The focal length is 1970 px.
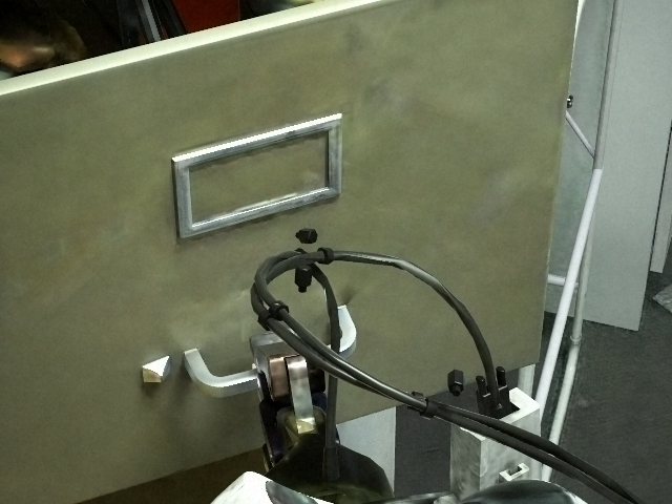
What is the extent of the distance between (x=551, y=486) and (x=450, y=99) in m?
0.27

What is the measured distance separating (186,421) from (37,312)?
13.8 centimetres

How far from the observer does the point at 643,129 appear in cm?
237.4

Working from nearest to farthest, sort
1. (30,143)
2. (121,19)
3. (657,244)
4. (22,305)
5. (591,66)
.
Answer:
(30,143), (22,305), (121,19), (591,66), (657,244)

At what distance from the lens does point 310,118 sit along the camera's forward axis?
977 millimetres

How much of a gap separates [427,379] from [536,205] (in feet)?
0.44

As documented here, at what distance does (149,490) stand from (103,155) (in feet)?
1.28

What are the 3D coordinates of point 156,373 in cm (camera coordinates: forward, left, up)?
(104.8, 9.5, -6.5)

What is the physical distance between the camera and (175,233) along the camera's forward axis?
994 millimetres

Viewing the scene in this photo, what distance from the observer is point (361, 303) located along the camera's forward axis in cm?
108.5

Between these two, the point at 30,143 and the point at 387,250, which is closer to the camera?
the point at 30,143

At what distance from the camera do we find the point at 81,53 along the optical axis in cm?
121.0

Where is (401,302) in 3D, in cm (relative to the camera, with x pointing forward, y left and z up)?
(109.8, -3.7, -2.8)

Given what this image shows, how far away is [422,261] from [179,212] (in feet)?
0.53

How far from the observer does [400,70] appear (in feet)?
3.21

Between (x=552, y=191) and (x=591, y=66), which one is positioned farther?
(x=591, y=66)

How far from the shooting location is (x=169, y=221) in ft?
3.23

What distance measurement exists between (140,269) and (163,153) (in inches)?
2.95

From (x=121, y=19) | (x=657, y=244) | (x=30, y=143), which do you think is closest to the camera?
(x=30, y=143)

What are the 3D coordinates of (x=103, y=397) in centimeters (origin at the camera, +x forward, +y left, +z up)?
(105.5, 12.5, -7.8)

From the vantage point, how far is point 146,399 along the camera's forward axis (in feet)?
3.51

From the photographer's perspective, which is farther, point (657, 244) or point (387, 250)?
point (657, 244)

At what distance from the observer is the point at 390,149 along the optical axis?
3.325ft
